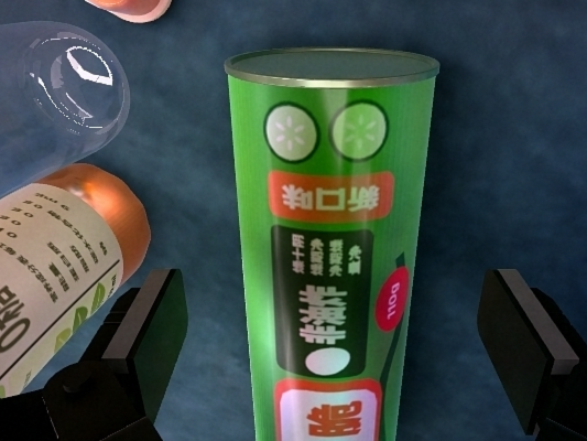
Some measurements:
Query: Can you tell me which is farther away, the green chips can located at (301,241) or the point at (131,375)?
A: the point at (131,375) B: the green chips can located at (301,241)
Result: B
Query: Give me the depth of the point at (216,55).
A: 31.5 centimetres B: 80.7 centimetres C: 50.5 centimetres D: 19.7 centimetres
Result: D
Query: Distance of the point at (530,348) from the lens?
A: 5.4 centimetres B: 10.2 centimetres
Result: B
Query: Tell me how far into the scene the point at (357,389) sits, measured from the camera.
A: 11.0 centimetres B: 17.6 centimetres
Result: B
